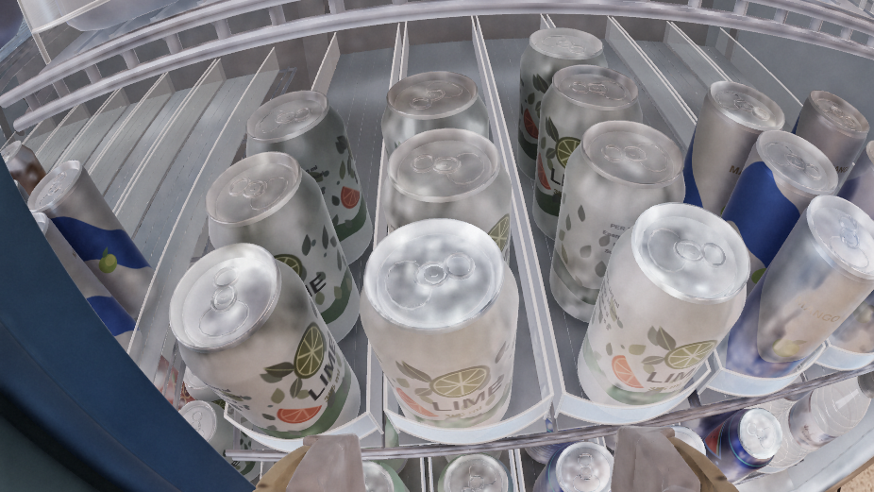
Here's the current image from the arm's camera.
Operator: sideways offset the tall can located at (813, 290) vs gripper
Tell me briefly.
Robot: Just about 15.3 cm to the right.
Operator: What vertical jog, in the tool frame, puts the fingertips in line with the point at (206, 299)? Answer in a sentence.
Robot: Shift 4.5 cm up to line up.
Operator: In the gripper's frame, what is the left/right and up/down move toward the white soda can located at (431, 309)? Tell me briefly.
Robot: 2.0 cm to the left and 4.3 cm up, roughly.
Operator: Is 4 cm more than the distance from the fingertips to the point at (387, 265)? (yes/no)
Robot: no
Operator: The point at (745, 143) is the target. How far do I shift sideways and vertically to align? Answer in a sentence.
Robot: Move the gripper 14.9 cm to the right and 12.2 cm up.
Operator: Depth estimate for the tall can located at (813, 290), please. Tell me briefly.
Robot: About 17.6 cm.
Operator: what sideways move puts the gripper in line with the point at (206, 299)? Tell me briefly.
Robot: Should be 11.9 cm to the left.
